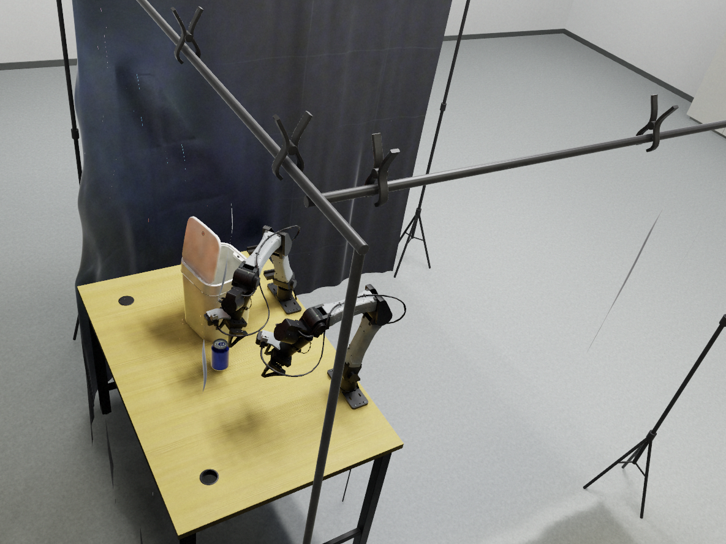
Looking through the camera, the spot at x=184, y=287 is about 2.56 m away.
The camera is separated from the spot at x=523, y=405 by 3.60 m.
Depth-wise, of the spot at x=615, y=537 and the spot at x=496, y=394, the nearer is the spot at x=615, y=537.
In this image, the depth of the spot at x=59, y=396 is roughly 3.21 m.
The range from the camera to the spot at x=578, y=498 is 3.19 m.
